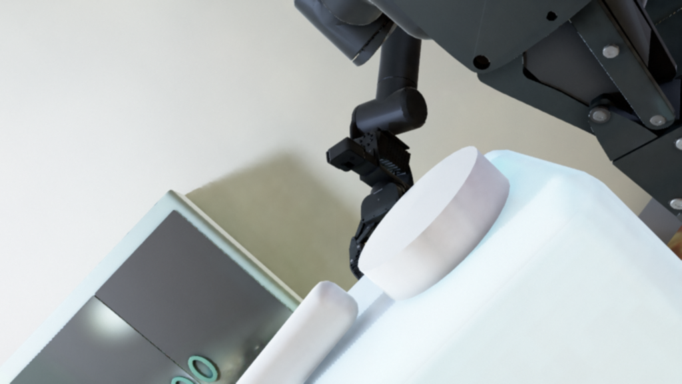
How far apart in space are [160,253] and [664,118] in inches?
48.70

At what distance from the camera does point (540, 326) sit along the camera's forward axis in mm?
233

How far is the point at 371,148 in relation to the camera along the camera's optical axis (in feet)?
2.91

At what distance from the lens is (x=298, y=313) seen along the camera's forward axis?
1.038 ft

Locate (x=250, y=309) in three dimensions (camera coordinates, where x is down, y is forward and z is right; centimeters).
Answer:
(28.2, 129.8, -21.8)

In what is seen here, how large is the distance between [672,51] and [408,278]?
0.60 metres

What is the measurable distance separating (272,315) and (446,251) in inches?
43.13

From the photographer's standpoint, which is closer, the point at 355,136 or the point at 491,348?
the point at 491,348

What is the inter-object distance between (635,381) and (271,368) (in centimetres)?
18.8

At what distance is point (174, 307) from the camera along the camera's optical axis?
1265 millimetres

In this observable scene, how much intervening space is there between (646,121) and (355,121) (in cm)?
84.7

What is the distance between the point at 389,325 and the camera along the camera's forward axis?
0.28m

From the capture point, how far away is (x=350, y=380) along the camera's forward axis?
0.889ft

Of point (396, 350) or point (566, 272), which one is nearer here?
point (566, 272)

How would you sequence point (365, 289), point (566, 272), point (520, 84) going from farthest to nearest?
point (365, 289) → point (566, 272) → point (520, 84)

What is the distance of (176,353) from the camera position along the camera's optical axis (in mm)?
1261

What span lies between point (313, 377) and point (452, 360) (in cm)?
11.1

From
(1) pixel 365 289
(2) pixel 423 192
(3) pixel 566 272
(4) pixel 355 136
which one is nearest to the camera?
(3) pixel 566 272

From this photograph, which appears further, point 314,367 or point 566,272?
point 314,367

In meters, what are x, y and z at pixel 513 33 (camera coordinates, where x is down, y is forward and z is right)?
(-0.039, 0.134, 0.043)

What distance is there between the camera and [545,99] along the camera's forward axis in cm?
16.6

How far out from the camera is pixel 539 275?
229mm

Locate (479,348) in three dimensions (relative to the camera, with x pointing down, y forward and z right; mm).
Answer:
(68, 235, 60)
